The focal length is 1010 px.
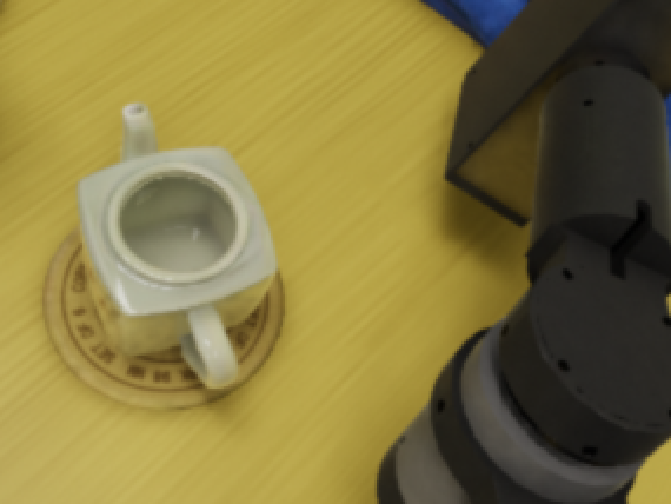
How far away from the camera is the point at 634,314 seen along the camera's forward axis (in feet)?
0.939

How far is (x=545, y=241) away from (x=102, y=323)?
0.197 meters

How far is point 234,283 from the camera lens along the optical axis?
14.88 inches

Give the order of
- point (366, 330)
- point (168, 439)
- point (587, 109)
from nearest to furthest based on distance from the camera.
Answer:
1. point (587, 109)
2. point (168, 439)
3. point (366, 330)

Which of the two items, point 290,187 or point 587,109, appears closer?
point 587,109

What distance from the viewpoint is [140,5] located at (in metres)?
0.504

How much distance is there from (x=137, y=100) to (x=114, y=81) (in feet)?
0.046

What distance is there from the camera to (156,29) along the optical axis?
50.0 centimetres

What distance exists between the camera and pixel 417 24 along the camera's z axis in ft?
1.768

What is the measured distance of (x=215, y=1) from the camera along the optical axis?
1.690 ft

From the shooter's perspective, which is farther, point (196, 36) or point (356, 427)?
point (196, 36)

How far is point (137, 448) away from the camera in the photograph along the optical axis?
41.5cm

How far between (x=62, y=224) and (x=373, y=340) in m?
0.143

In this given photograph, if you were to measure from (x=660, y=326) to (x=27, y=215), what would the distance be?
0.277m

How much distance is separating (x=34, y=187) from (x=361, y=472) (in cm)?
18.6

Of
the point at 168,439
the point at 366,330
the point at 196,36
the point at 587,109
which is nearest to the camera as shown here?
the point at 587,109

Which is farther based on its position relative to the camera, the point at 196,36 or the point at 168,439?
the point at 196,36

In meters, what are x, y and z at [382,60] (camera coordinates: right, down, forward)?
(0.025, -0.100, 0.523)

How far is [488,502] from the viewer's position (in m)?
0.278

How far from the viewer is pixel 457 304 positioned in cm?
47.3

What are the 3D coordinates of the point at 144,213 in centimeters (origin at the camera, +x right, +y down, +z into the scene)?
(-7.8, -1.6, 42.8)

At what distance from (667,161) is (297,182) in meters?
0.199

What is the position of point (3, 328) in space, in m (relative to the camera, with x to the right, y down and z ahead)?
(-0.132, 0.030, 0.424)
